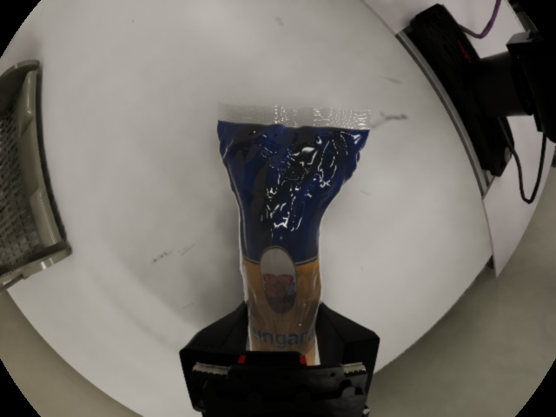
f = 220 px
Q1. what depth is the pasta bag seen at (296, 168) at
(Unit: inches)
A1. Its depth is about 4 inches.

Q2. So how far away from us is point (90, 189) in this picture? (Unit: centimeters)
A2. 15 centimeters, roughly.

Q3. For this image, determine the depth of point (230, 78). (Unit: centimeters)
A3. Its depth is about 14 centimeters.

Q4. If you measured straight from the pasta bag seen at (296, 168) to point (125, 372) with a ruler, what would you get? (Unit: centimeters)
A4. Approximately 37 centimeters.

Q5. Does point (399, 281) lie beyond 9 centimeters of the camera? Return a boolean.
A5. True

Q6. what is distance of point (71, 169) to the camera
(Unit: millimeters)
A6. I'd say 141 millimeters.

